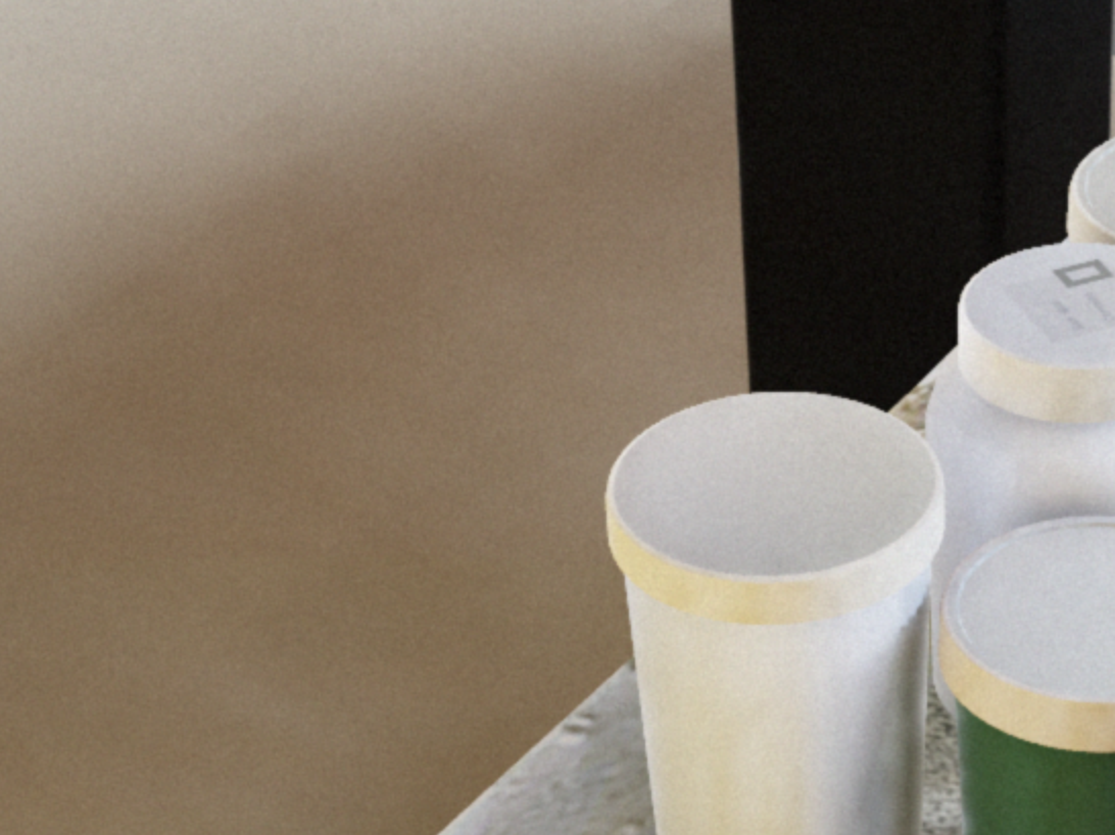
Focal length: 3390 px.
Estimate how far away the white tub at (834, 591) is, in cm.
93.2
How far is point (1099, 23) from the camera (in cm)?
195.0
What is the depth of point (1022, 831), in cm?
91.5
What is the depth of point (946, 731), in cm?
103.3
